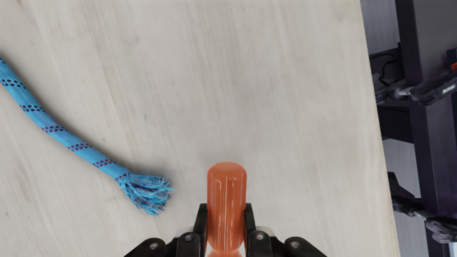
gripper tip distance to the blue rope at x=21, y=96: 20.5 cm
